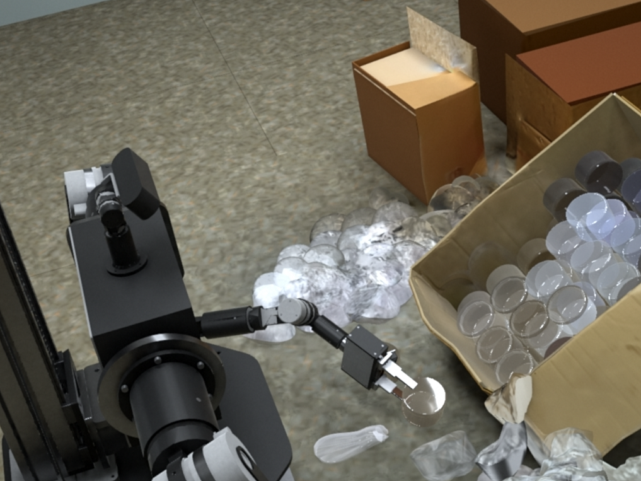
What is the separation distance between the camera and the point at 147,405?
1.632 m

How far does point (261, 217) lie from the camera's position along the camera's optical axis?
318.2 centimetres

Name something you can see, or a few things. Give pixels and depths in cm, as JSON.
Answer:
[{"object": "clear container", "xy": [429, 395], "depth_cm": 229.9}, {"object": "brown cardboard box", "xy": [431, 115], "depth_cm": 295.0}]

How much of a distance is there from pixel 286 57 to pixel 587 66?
1407mm

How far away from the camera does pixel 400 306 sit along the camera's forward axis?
8.980ft

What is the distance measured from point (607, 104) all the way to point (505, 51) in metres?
0.810

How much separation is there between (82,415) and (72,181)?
0.528 metres

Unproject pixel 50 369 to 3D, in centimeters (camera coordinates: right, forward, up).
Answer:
(-45.2, 181.7, -21.5)

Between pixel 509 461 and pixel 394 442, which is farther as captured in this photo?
pixel 394 442

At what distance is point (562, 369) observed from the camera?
2.099 m

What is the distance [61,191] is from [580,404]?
196.3 centimetres

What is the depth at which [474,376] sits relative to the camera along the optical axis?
222.9cm

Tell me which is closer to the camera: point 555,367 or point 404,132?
point 555,367

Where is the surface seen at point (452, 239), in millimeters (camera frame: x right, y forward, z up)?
(304, 2507, 1)

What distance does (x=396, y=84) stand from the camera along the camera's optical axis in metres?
3.082

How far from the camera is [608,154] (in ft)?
8.341

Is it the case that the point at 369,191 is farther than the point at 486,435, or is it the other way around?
the point at 369,191

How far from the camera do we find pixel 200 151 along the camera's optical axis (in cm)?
353.4
